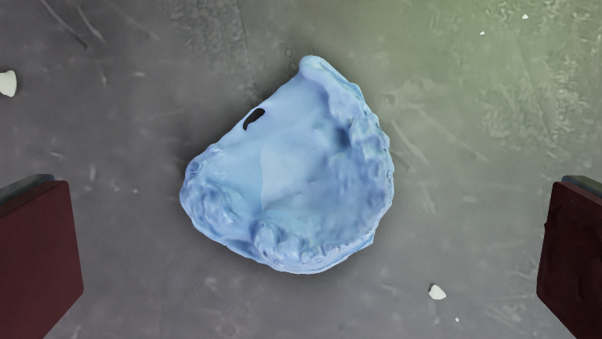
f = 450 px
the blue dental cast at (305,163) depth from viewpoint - 0.159 metres
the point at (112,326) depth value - 0.161 metres
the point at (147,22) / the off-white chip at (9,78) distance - 0.057 metres
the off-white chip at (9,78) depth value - 0.173 metres
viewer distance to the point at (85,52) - 0.178 metres
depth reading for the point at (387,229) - 0.162 metres
